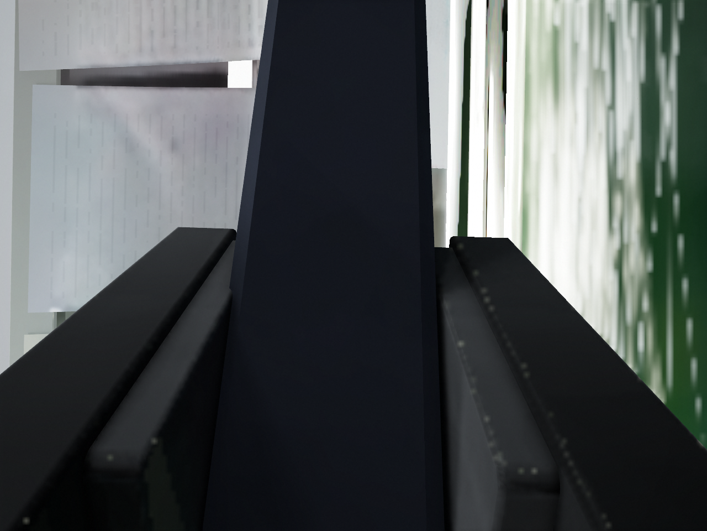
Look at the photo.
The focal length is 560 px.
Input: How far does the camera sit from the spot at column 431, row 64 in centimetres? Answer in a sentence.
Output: The spot at column 431, row 64 appears at a camera distance of 54.9 cm.
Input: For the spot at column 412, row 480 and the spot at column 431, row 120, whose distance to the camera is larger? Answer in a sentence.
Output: Ranking the spot at column 412, row 480 and the spot at column 431, row 120 by depth, the farther comes out as the spot at column 431, row 120.
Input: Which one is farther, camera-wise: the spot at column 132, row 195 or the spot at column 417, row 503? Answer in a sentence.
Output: Between the spot at column 132, row 195 and the spot at column 417, row 503, the more distant from the lens is the spot at column 132, row 195.
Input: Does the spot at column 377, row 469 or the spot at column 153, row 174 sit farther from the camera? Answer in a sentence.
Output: As for the spot at column 377, row 469 and the spot at column 153, row 174, the farther away is the spot at column 153, row 174.
